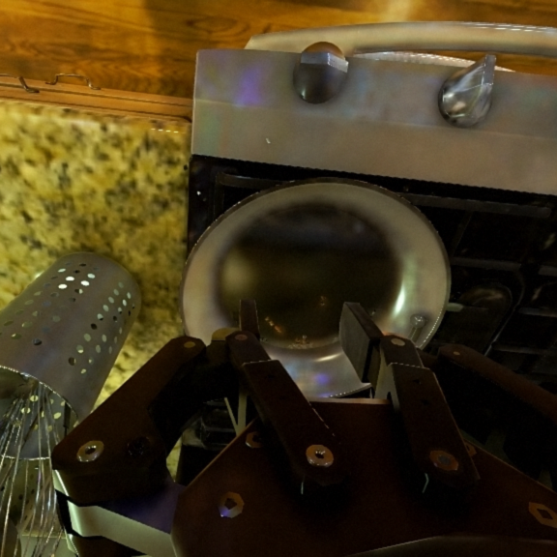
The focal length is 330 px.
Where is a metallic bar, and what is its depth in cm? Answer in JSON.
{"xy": [407, 41], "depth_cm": 33.8}
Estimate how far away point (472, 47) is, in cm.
33.9
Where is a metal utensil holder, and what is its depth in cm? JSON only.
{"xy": [98, 278], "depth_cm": 35.5}
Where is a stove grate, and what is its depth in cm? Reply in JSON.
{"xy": [537, 352], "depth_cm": 41.7}
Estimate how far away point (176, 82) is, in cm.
108.2
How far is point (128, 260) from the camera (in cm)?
39.6
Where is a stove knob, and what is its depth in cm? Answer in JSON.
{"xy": [455, 99], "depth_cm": 29.1}
